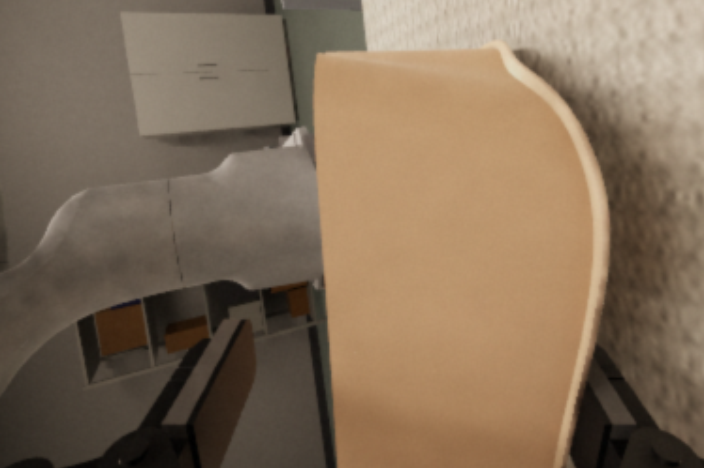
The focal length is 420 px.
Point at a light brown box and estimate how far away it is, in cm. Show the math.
Position in the image: (409, 211)
Endpoints: (326, 291), (607, 271)
Span in pixels = sqrt((607 - 326)**2 + (291 - 271)**2) = 282 px
True span ~ 6.1 cm
Distance from the camera = focal length * true span / span in pixels = 420 * 6.1 / 282 = 9.1 cm
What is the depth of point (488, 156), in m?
0.086
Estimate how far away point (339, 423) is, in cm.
11.0
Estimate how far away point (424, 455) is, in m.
0.111
